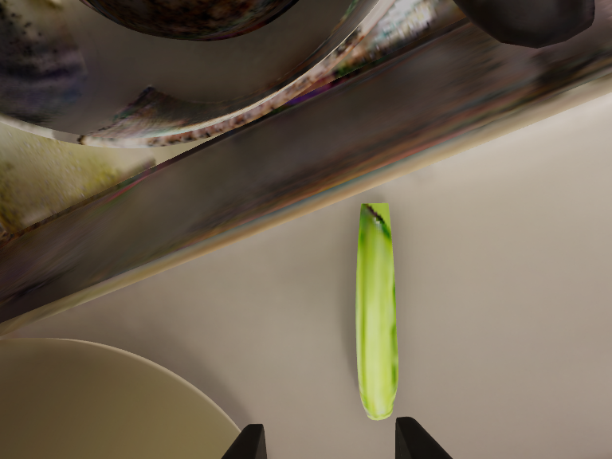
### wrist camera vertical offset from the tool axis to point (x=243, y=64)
From the hand camera's perspective, point (x=243, y=64) is offset from the gripper centerline by 37 mm up.

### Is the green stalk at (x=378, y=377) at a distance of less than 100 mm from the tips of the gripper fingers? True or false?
true

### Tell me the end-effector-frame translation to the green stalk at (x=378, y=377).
The TCP reaches the green stalk at (x=378, y=377) after a tool-frame translation of 13 mm to the right, 12 mm down and 36 mm forward.

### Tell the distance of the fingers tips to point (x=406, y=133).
Distance from the fingertips to point (x=406, y=133): 114 mm.

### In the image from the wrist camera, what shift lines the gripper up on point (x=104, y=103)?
To center point (x=104, y=103) on the tool axis, the gripper moves 105 mm to the left and 19 mm up.

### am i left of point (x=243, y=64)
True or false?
false

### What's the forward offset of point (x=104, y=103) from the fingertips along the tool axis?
To be level with point (x=104, y=103), the gripper must still advance 216 mm.

